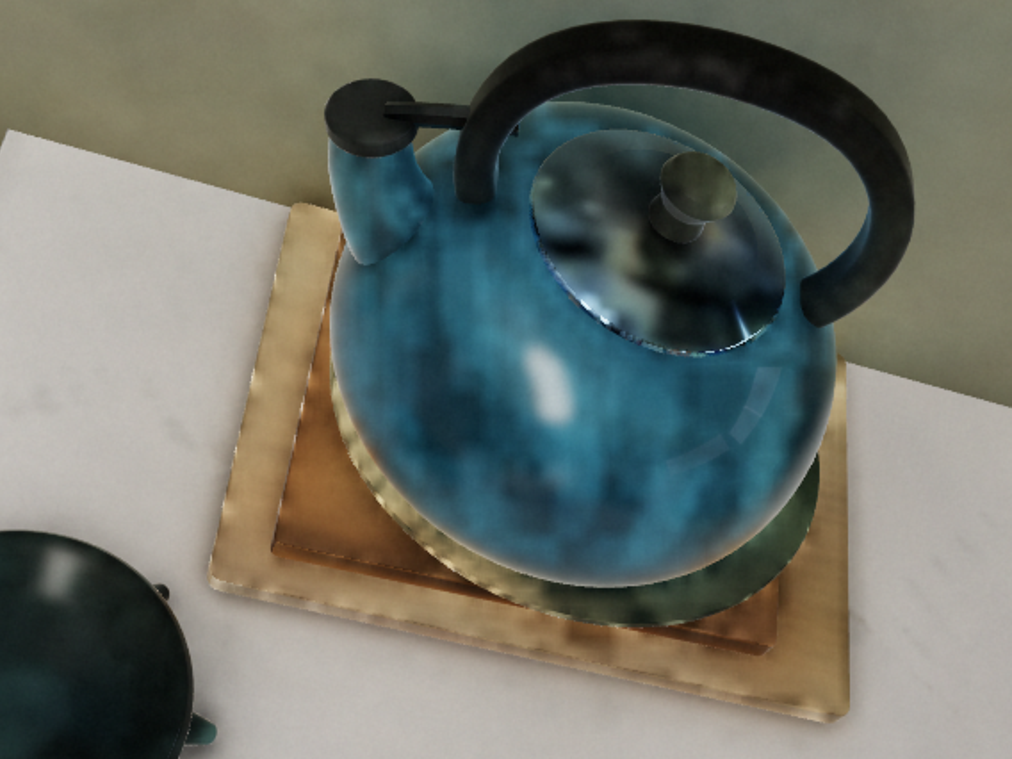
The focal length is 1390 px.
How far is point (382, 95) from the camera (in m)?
0.47
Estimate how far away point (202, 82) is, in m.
0.61
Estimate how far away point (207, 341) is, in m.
0.62
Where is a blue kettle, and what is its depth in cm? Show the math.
Position in the image: (619, 296)
Edge pixels: (616, 19), (630, 585)
Apparent span = √((630 − 616)² + (585 − 19)²) = 566 px
Actual span ≈ 20.0 cm
Distance from the camera = focal length × actual span ÷ apparent span = 1390 × 20.0 ÷ 566 = 49.1 cm
